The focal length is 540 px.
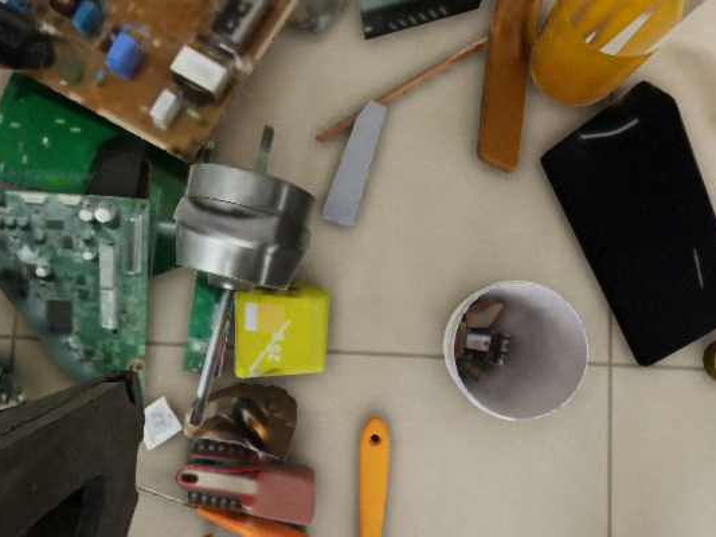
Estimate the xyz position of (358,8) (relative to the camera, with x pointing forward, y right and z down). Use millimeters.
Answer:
(388, 0, -185)

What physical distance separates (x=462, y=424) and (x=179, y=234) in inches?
8.58

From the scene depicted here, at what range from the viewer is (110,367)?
0.351 meters

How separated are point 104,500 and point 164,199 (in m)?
0.313

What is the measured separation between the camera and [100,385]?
2.74 inches

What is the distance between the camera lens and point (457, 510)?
1.173 feet

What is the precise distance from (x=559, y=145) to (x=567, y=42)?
7.2 centimetres

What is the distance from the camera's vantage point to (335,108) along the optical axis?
381mm

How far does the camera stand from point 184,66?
32.8 centimetres

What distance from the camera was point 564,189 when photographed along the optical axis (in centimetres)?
36.6

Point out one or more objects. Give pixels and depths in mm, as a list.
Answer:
- green circuit board [70,270]: 338 mm
- silver electric motor [250,215]: 293 mm
- black tablet [670,302]: 360 mm

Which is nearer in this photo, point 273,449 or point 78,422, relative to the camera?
point 78,422

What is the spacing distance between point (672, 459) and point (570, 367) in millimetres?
112

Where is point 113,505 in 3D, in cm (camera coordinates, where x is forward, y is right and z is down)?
(6.9, -3.1, 3.0)

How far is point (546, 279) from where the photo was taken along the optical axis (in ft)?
1.221

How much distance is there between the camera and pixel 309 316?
0.350m

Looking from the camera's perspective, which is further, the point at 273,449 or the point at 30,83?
the point at 30,83
